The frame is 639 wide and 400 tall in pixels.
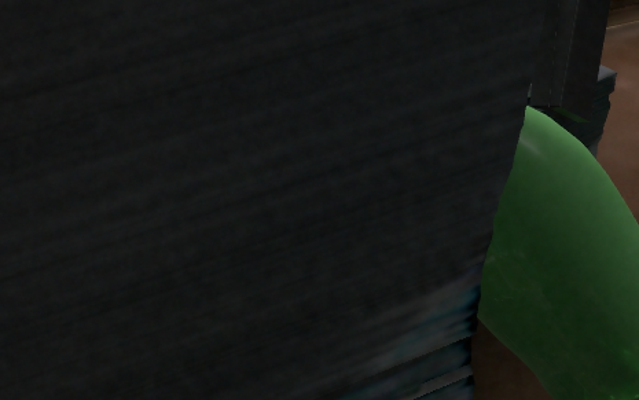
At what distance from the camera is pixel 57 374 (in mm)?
378

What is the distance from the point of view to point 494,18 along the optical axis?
1.208 feet

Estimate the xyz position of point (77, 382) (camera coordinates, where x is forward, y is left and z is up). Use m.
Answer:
(0.385, 0.064, -0.048)

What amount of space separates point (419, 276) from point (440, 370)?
0.05 meters

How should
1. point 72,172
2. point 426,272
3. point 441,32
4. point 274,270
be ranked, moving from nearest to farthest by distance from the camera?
point 72,172, point 441,32, point 274,270, point 426,272

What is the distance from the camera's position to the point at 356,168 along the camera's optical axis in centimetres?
38.1

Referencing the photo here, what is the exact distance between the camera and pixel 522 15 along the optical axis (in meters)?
0.37

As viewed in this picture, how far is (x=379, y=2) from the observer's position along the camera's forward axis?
34.5 cm

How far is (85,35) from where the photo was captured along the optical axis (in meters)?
0.31

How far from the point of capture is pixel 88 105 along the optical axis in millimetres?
321

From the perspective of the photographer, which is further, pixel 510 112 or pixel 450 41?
pixel 510 112

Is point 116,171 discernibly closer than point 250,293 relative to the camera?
Yes

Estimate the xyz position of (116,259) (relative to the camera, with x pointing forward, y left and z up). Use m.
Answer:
(0.358, 0.050, -0.015)

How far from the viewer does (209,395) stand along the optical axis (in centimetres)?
41.7

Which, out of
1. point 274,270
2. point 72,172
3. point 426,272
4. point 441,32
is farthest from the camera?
point 426,272

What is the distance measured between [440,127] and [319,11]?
0.06 m

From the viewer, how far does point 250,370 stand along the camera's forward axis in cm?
42.0

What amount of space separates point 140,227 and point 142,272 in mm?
17

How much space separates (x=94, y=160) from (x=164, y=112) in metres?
0.02

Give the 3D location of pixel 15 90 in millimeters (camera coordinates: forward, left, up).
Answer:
(308, 65, 23)

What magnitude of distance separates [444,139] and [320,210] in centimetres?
3.9

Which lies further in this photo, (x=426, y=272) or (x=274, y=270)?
(x=426, y=272)
